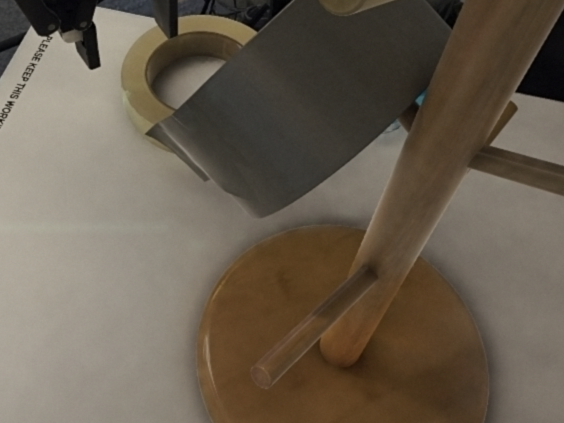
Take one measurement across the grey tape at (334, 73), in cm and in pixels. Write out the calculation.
Physical size ≈ 4.9 cm
Edge pixels: (255, 34), (360, 150)
Size in pixels = √((360 - 255)² + (150 - 34)²) = 156 px
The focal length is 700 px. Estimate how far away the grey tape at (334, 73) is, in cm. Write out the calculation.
Distance from the camera = focal length · physical size / size in pixels = 700 · 4.9 / 156 = 22.0 cm
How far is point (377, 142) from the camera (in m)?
0.500
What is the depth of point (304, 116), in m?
0.218
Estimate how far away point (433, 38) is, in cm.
22.9
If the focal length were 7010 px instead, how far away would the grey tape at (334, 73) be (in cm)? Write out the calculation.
Distance from the camera = focal length · physical size / size in pixels = 7010 · 4.9 / 156 = 220.2 cm
